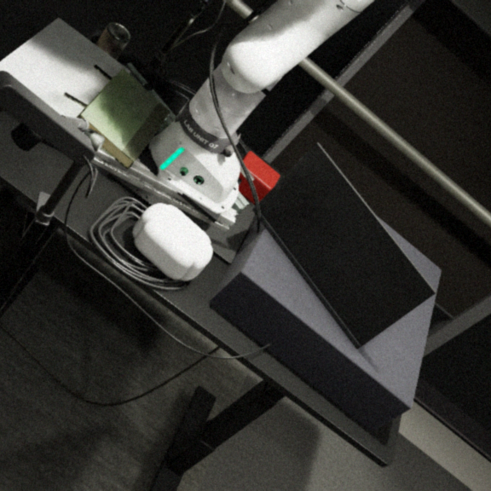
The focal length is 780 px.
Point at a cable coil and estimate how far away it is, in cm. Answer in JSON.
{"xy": [123, 216], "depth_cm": 154.9}
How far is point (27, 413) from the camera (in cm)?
224.8
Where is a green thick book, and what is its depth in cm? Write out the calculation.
Position in the image: (121, 106)
Edge pixels: (97, 94), (149, 141)
Size in the image = sqrt((149 - 97)**2 + (141 - 94)**2) = 70 px
True size ~ 14.2 cm
Distance from the camera = focal length * true size / size in the image = 780 * 14.2 / 70 = 158.2 cm
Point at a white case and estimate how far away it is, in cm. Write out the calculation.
Position in the image: (189, 257)
Edge pixels: (141, 214), (202, 269)
Size in the image = sqrt((202 - 141)**2 + (269 - 214)**2) = 82 px
True size ~ 15.7 cm
Distance from the camera = focal length * true size / size in the image = 780 * 15.7 / 82 = 149.3 cm
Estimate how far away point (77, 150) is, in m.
1.03
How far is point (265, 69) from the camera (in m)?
1.37
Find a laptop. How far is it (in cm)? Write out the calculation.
Position in the image: (324, 251)
Edge pixels: (283, 176), (397, 321)
Size in the image = sqrt((397 - 283)**2 + (321 - 176)**2) = 184 px
True size ~ 35.4 cm
Distance from the camera = focal length * true size / size in the image = 780 * 35.4 / 184 = 150.1 cm
